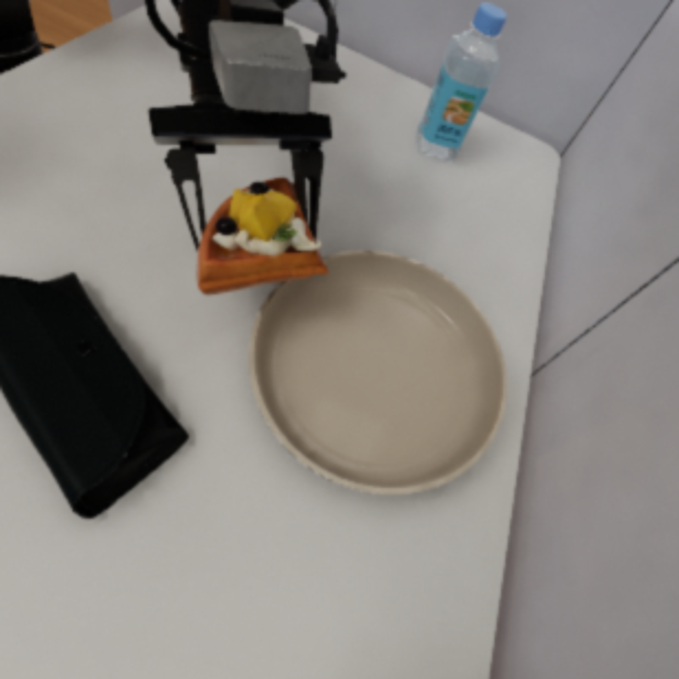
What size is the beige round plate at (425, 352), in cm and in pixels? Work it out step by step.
Physical size ≈ 20.7 cm
Opposite edges: (248, 372), (504, 372)
Apparent size = 504 − 248 = 256 px
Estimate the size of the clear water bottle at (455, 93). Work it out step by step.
Physical size ≈ 14.7 cm
Opposite edges: (426, 155), (484, 35)
Apparent size = √((484 − 426)² + (155 − 35)²) = 133 px
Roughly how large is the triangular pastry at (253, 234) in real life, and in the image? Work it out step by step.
Physical size ≈ 7.1 cm
Opposite edges: (200, 244), (307, 225)
Apparent size = √((307 − 200)² + (244 − 225)²) = 109 px
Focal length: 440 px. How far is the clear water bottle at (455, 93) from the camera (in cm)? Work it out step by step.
Depth = focal length × physical size ÷ apparent size = 440 × 14.7 ÷ 133 = 48.6 cm
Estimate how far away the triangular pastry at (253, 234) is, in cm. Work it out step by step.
Depth = focal length × physical size ÷ apparent size = 440 × 7.1 ÷ 109 = 28.7 cm
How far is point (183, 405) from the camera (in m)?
0.317
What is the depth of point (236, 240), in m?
0.280
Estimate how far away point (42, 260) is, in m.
0.345
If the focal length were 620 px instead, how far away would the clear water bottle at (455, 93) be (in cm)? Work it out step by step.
Depth = focal length × physical size ÷ apparent size = 620 × 14.7 ÷ 133 = 68.5 cm
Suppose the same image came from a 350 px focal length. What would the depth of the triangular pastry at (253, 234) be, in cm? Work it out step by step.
Depth = focal length × physical size ÷ apparent size = 350 × 7.1 ÷ 109 = 22.8 cm
